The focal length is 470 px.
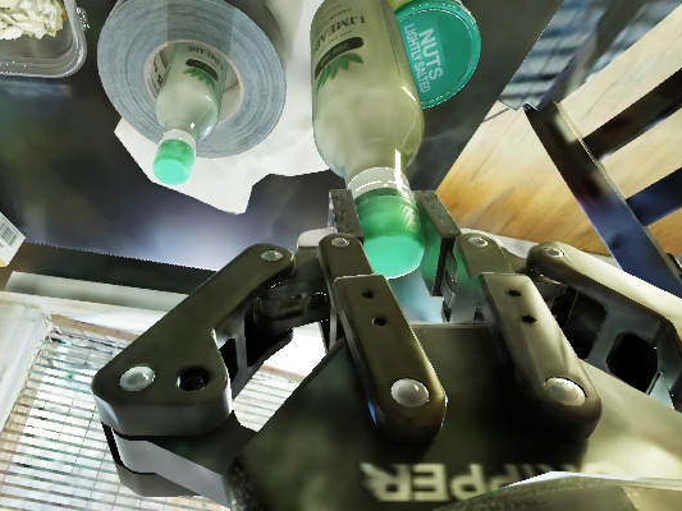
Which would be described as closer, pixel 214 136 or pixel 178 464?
pixel 178 464

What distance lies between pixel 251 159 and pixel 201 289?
42.6 centimetres

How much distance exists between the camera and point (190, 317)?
0.313 feet

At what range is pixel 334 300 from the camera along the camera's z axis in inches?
4.14

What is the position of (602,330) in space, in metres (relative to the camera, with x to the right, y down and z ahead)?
(0.063, 0.018, 0.116)

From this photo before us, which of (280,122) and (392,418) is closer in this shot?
(392,418)

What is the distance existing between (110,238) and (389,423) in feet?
2.022

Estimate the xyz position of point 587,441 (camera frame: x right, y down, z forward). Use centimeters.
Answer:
(4.0, 3.0, 7.7)

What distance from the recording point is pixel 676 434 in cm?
8.0

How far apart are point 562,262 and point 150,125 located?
1.287 feet

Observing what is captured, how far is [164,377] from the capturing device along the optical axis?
0.265 ft

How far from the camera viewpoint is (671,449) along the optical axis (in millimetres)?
77

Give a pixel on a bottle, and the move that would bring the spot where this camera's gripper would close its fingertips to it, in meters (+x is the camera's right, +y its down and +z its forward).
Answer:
(347,127), offset (-0.012, -0.034, 0.007)

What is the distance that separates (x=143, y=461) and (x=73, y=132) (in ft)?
1.600

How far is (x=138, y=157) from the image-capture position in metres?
0.490

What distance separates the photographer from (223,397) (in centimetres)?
8.1

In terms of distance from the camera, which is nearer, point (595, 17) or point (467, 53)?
point (467, 53)

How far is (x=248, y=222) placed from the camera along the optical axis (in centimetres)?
59.4
